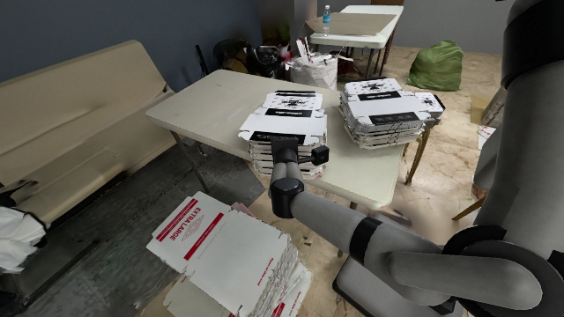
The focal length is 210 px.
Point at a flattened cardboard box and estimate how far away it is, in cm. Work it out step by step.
Pixel: (289, 107)
Edge pixels: (249, 114), (325, 121)
Span in the image = √((325 − 249)² + (121 − 114)²) = 76 px
True span ≈ 26.2 cm
Distance from the camera = focal length × true span ÷ span in the image = 210 × 26.2 ÷ 76 = 72.4 cm
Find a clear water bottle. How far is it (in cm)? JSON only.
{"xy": [327, 11], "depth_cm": 159.5}
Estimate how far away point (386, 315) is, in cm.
86.2
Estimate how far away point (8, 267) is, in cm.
97.4
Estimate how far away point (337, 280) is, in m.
0.982
